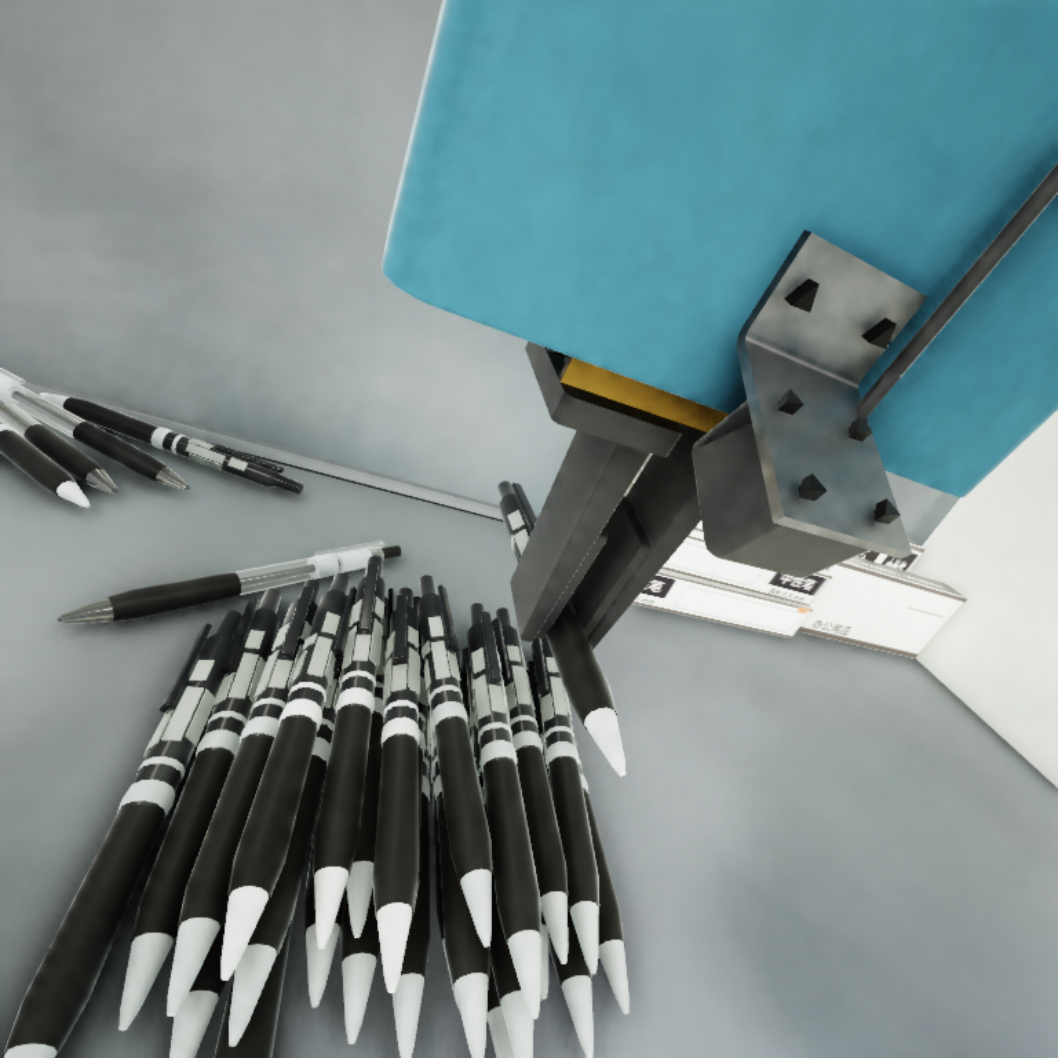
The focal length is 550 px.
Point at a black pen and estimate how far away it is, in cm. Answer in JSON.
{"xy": [588, 689], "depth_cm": 13.4}
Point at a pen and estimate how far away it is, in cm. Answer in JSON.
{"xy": [121, 606], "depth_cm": 19.1}
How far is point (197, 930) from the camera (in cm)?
11.5
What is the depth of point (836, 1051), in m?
0.161
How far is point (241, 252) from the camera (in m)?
0.301
